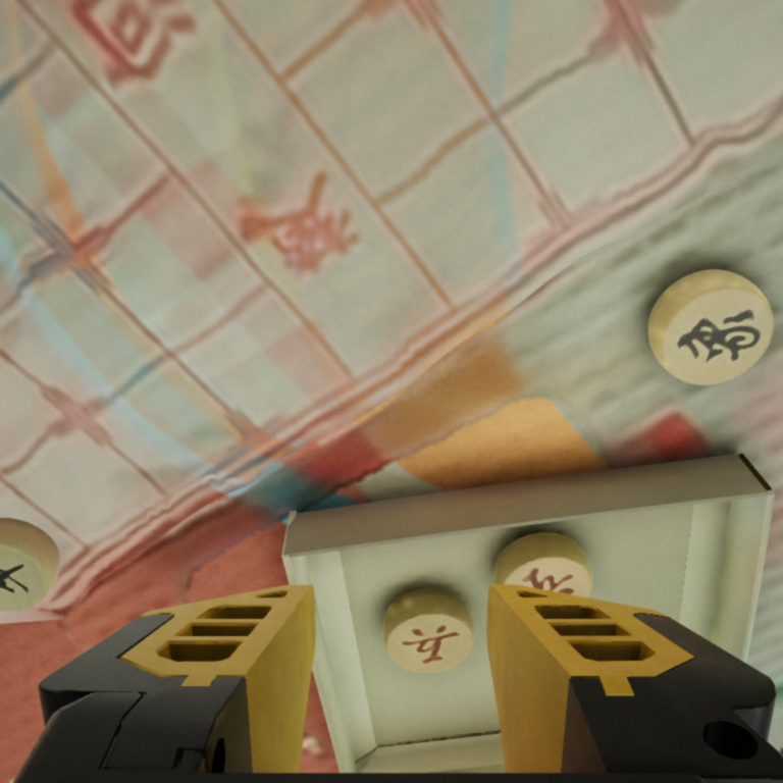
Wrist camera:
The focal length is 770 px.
the red soldier at (416, 624) real width	2.6 cm
true distance the red soldier at (416, 624) to the black elephant at (737, 330)	11.4 cm
the black elephant range from camera	17.3 cm
sensor-to-red soldier at (416, 624) distance	21.6 cm
